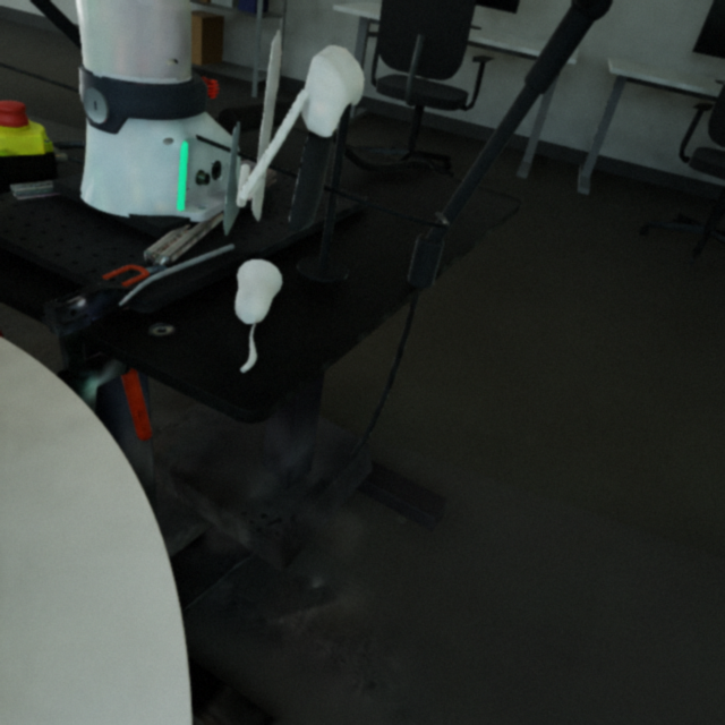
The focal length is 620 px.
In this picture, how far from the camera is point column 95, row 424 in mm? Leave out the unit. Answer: 480
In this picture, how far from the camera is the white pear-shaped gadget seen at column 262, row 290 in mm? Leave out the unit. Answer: 612
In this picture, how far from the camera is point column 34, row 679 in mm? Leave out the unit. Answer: 321
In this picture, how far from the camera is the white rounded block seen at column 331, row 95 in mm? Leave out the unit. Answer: 543
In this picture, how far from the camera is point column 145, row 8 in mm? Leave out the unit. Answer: 591
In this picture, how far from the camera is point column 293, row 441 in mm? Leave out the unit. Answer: 1220
